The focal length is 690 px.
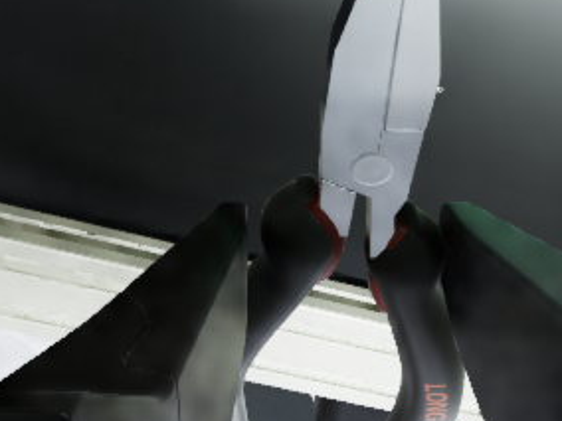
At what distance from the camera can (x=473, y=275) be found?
9.5 centimetres

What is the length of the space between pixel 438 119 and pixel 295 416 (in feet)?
1.036

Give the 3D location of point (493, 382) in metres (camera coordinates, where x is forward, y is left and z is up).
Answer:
(0.092, -0.027, -0.022)

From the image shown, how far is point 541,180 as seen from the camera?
25.0 centimetres

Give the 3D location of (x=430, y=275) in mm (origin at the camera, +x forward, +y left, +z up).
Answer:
(106, -22, -10)

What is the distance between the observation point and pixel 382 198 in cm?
9.7

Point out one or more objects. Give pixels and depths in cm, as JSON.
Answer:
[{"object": "pliers", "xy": [378, 99], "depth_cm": 8.4}]

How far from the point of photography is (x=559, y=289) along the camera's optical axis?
79mm

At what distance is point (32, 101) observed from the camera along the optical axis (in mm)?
223

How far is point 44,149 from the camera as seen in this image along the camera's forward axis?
23.3 centimetres

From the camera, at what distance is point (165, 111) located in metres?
0.227

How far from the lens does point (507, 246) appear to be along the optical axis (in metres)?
0.091
